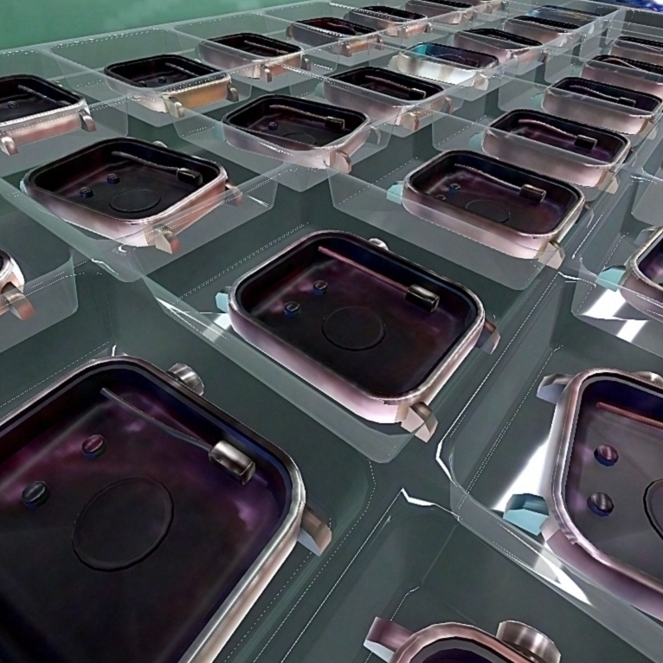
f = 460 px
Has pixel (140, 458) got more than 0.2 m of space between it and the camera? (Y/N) N.
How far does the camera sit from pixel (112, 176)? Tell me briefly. Seen from the camera, pixel (112, 176) lies at a depth of 0.131 m.
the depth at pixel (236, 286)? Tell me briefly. From where the picture was taken, pixel (236, 286) is about 0.090 m away.
